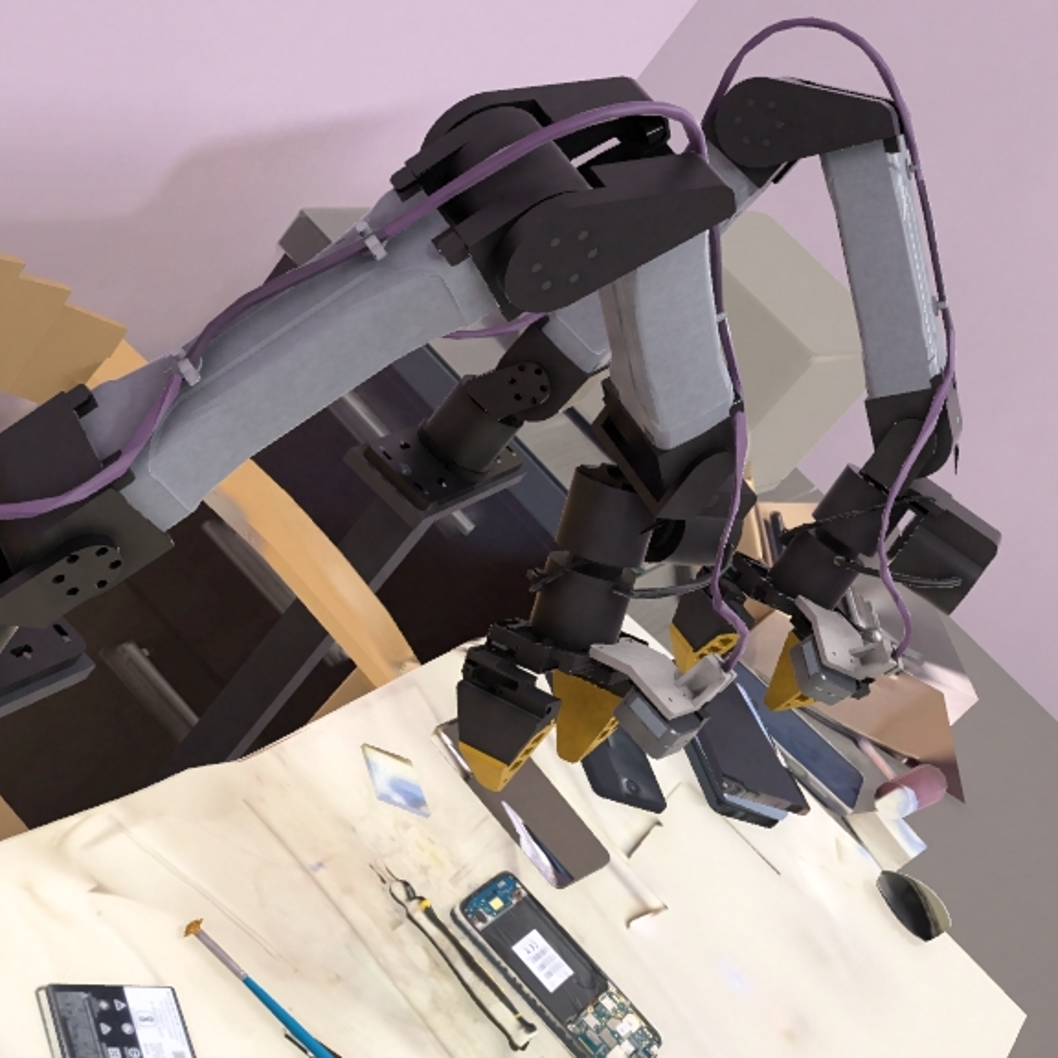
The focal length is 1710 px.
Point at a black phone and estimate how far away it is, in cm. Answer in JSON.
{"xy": [746, 742], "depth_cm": 131.6}
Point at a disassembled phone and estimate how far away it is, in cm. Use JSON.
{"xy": [590, 1003], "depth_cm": 98.7}
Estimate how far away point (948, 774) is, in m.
1.55
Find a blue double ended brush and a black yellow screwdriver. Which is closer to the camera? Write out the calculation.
Blue double ended brush: pixel (217, 954), depth ≈ 83.1 cm
Black yellow screwdriver: pixel (487, 998), depth ≈ 92.5 cm
Depths: 83.1 < 92.5
Closer to the camera: blue double ended brush
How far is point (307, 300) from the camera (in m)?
0.79
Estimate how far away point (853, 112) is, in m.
1.19
